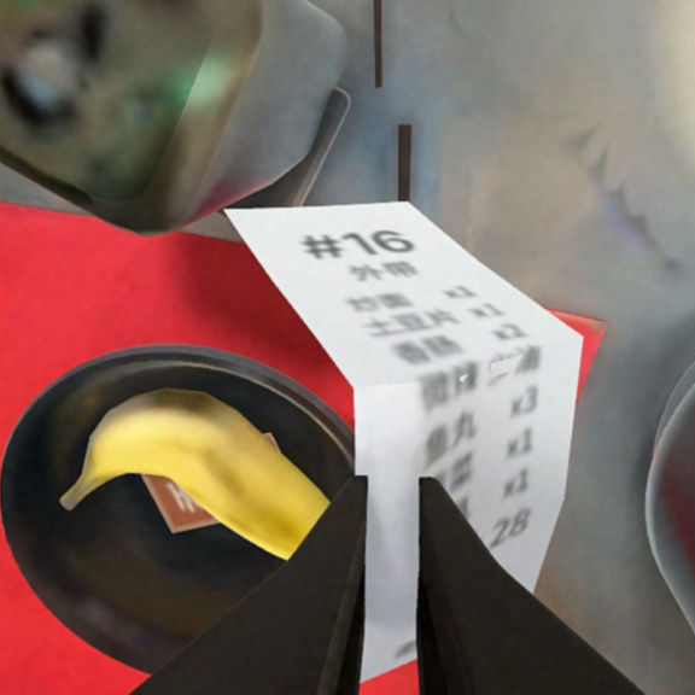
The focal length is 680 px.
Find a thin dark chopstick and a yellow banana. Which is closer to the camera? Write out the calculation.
Thin dark chopstick: at (401, 128), depth ≈ 31.8 cm
Yellow banana: at (253, 506), depth ≈ 35.4 cm
Comparison: 31.8 < 35.4
Closer to the camera: thin dark chopstick
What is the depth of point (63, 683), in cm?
45.4
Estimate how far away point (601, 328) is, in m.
0.347
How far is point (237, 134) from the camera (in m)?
0.176
